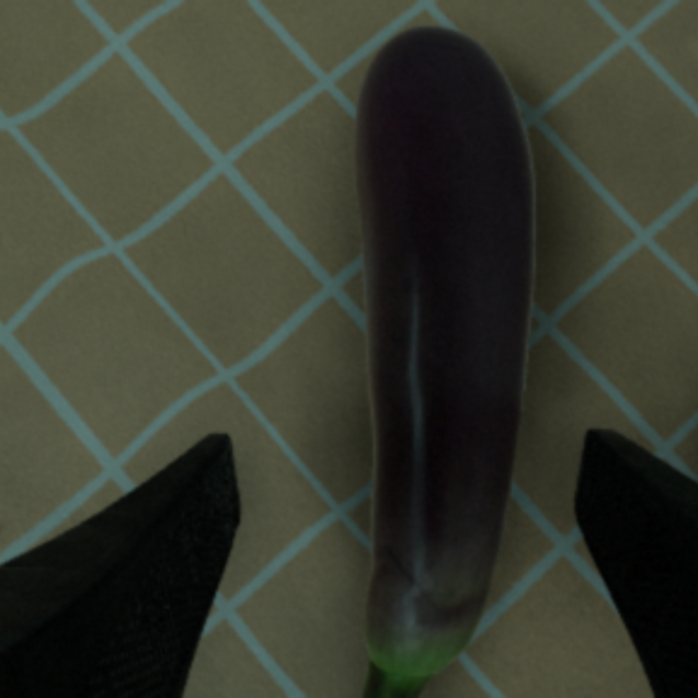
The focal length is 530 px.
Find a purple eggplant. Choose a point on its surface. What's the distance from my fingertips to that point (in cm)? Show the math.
Where the fingertips would meet: pixel (408, 466), depth ≈ 11.8 cm
Purple eggplant: pixel (476, 284), depth ≈ 10.9 cm
Ahead = object depth − fingertip depth = 10.9 − 11.8 = -0.9 cm
Right of the fingertips ≈ 1.3 cm
Down from the fingertips ≈ -4.0 cm
Distance = √(ahead² + right² + down²) = √((-0.9)² + 1.3² + (-4.0)²) = 4.3 cm
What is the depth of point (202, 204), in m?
0.151
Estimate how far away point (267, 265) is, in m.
0.150
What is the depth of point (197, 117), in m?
0.154
